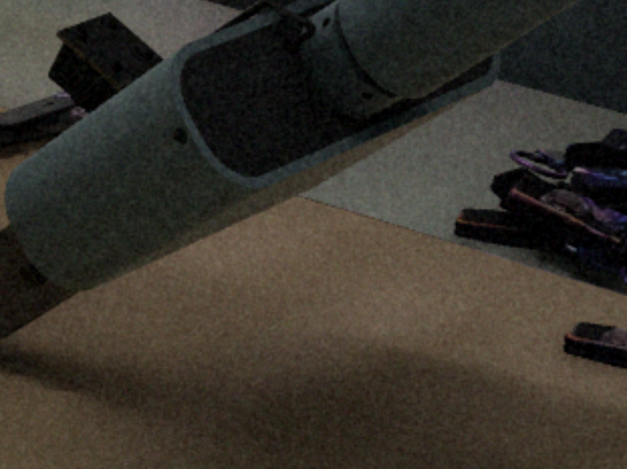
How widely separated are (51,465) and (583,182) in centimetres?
29.7

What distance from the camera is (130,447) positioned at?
46.79 inches

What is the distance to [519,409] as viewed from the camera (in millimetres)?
1238

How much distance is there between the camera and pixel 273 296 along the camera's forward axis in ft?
4.32

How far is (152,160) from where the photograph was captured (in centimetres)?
107.9

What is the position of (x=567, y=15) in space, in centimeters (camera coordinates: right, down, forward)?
(11.0, -9.6, 160.6)

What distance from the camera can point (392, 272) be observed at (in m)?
1.35

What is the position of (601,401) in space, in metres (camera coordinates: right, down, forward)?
(0.097, 0.056, 1.250)

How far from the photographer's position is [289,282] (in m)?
1.33

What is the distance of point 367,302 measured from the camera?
1.32 m

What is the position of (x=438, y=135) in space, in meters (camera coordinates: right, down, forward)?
(0.051, -0.040, 1.512)

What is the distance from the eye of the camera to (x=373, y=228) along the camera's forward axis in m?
1.39

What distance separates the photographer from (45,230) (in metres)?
1.11
